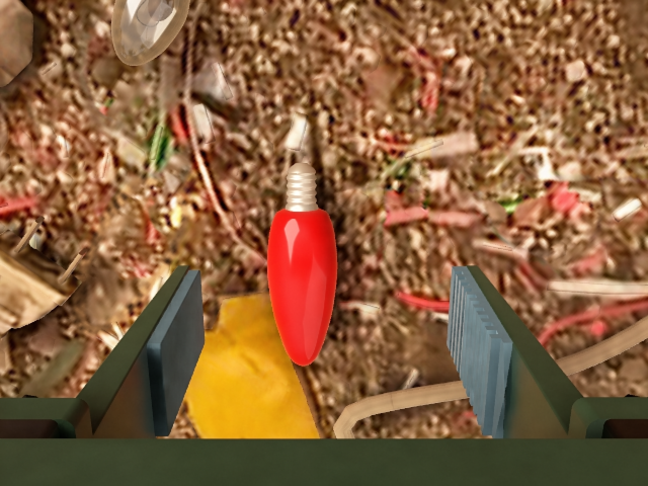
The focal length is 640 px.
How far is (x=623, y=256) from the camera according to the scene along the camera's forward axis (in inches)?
9.20

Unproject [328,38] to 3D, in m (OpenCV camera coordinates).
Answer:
(0.001, -0.067, 0.209)

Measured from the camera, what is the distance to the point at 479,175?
224mm

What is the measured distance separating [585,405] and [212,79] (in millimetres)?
160

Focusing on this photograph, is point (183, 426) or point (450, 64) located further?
point (183, 426)

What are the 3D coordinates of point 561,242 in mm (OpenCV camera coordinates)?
(86, 0, 231)

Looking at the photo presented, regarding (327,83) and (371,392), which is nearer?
(327,83)

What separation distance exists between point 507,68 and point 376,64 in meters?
0.044

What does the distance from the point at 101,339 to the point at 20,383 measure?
1.54 inches

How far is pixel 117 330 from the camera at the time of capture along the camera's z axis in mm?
239

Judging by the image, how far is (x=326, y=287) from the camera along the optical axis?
0.214 m

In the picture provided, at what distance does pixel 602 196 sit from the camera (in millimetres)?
227

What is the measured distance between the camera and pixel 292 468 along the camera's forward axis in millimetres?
80

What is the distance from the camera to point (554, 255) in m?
0.232

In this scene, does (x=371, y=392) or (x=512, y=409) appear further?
(x=371, y=392)

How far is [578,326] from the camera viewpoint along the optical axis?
24.2 centimetres

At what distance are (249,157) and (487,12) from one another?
0.092 meters
